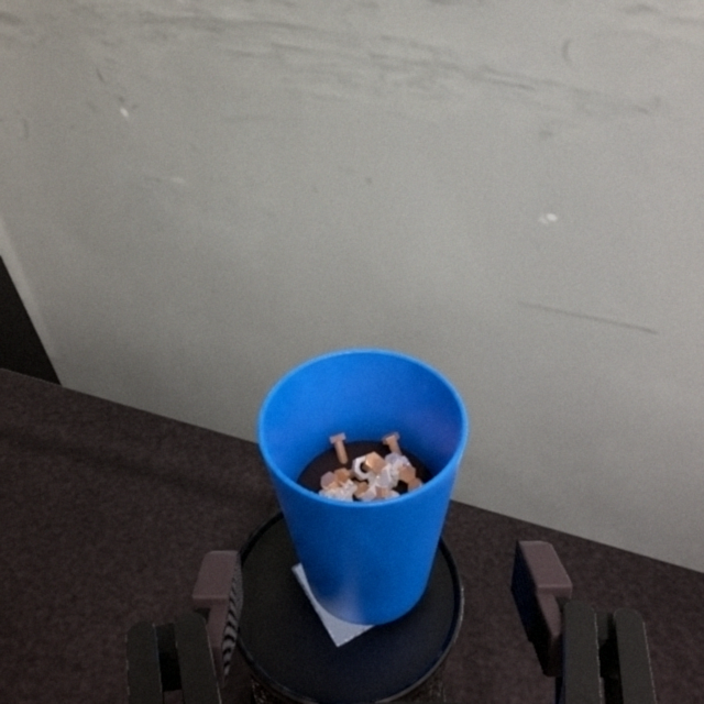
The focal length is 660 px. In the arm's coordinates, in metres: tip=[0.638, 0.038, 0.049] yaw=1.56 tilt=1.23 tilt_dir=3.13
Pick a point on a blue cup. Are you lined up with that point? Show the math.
Blue cup: pixel (404, 395)
Where the gripper would land if lowered straight down: (373, 668)
Error right in the image ~ 0.012 m
Error up in the image ~ 0.059 m
Image right, in the arm's axes = (cos(yaw), sin(yaw)) = (cos(1.56), sin(1.56)) = (0.011, 1.000)
Image up, in the arm's axes = (-sin(yaw), cos(yaw)) = (-1.000, 0.011)
Move = error right * image right + error up * image up = 0.012 * (0.011, 1.000) + 0.059 * (-1.000, 0.011) = (-0.059, 0.013) m
Target = tip + move = (0.638, 0.038) + (-0.059, 0.013) = (0.579, 0.051) m
Distance to move = sqrt((-0.059)**2 + 0.013**2) = 0.060 m
Lined up (within 0.02 m)? 0.060 >= 0.02, so no
